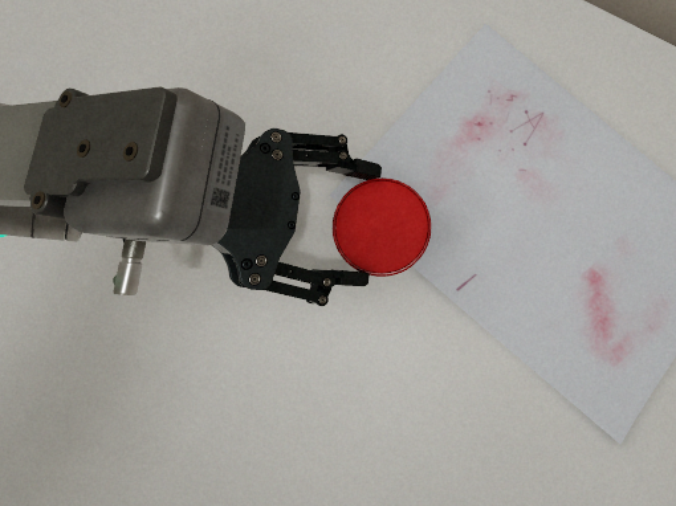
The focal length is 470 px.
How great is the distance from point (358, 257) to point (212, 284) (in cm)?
13.5

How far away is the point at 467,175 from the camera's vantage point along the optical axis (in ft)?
1.215

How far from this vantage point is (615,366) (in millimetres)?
355

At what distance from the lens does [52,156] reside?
151mm

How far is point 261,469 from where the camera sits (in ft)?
1.261

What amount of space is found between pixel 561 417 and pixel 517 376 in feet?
0.151

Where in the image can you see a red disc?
(382, 228)

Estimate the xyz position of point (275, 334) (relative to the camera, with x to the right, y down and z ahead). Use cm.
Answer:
(-4.1, 5.7, 38.6)

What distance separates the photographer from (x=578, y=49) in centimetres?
36.4

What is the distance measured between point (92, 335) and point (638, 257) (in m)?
0.427

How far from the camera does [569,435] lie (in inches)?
14.19

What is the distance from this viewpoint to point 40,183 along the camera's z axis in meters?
0.152

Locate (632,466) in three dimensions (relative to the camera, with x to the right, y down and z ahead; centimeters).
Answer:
(23.3, 16.4, 35.5)

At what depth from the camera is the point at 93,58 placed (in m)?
0.405
